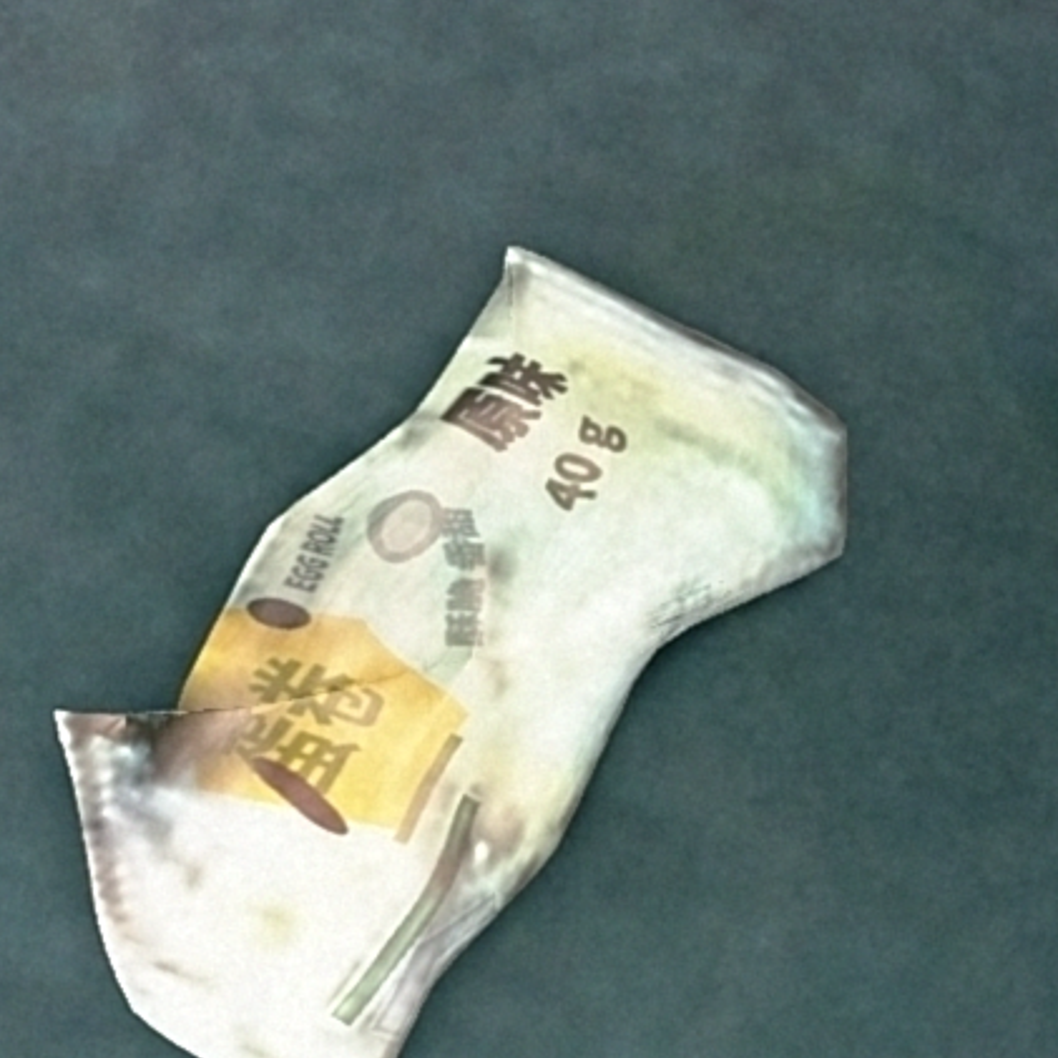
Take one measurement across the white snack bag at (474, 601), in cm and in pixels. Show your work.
Real span: about 20.1 cm
Endpoints: (130, 1006), (703, 334)
Apparent span = sqrt((703 - 130)^2 + (1006 - 334)^2) = 883 px
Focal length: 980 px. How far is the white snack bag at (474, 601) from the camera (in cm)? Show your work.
Distance from the camera = focal length * real span / apparent span = 980 * 20.1 / 883 = 22.3 cm
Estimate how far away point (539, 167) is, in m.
0.262
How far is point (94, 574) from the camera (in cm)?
23.7
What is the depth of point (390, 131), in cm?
26.4
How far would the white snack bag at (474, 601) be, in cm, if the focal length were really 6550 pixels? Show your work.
Distance from the camera = focal length * real span / apparent span = 6550 * 20.1 / 883 = 149.1 cm
